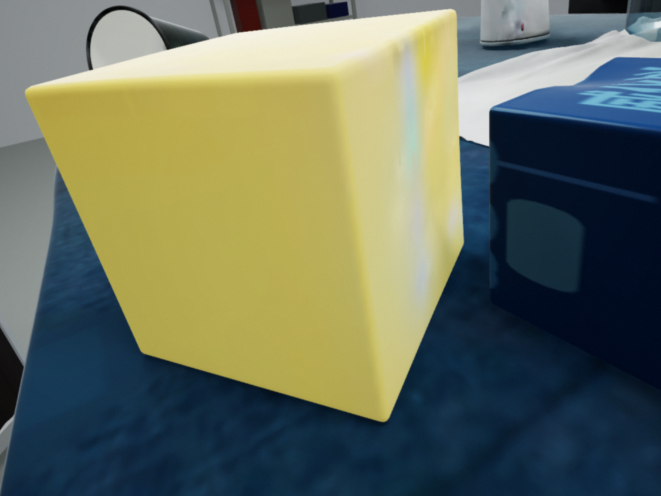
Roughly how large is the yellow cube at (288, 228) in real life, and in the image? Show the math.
Physical size ≈ 9.3 cm
Opposite edges: (94, 249), (462, 210)
Apparent size = √((462 - 94)² + (249 - 210)²) = 370 px
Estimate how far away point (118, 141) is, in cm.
8.5
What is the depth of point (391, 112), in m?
0.08
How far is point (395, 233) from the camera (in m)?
0.09
